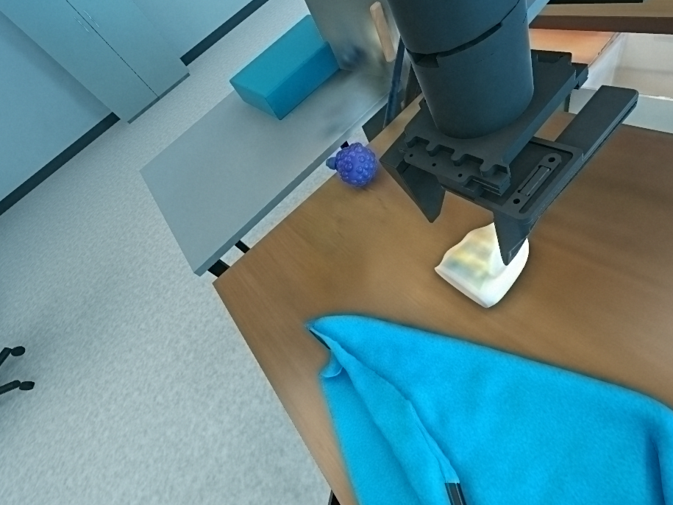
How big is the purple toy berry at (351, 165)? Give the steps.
Actual span: about 5.2 cm
Opposite edges: (340, 178), (368, 148)
Apparent span = sqrt((368 - 340)^2 + (178 - 148)^2) = 41 px
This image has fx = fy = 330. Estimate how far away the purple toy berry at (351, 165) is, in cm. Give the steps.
Distance = focal length * actual span / apparent span = 330 * 5.2 / 41 = 41.9 cm
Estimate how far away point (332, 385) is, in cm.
30.7
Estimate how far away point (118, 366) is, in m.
1.561
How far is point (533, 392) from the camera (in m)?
0.239
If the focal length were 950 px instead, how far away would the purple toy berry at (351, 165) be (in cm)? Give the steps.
Distance = focal length * actual span / apparent span = 950 * 5.2 / 41 = 120.5 cm
